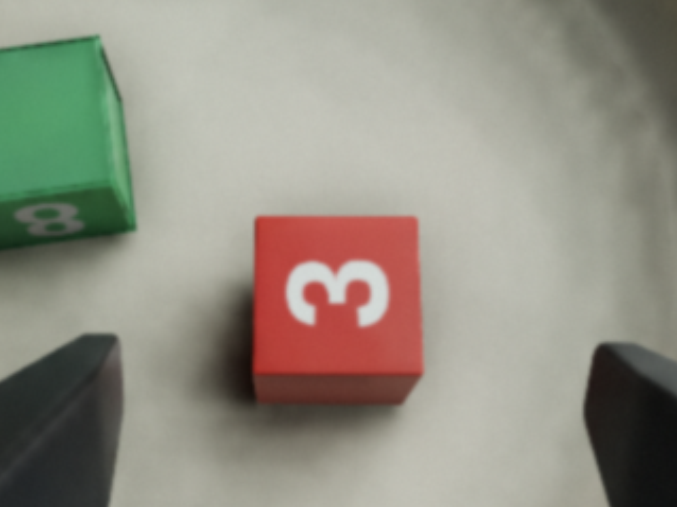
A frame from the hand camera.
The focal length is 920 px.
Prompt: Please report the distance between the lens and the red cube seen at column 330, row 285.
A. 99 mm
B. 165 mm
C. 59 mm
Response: B.

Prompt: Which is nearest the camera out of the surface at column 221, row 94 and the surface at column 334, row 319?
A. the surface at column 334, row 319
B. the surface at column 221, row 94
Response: A.

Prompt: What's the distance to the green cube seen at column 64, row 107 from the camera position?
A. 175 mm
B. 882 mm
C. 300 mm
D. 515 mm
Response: A.

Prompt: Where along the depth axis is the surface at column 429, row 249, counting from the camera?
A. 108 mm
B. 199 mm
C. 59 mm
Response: B.

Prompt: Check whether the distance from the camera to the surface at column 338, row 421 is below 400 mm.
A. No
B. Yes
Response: B.

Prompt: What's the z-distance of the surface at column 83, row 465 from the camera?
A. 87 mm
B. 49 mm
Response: A.

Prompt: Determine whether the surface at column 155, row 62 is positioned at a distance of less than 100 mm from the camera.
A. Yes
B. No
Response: B.

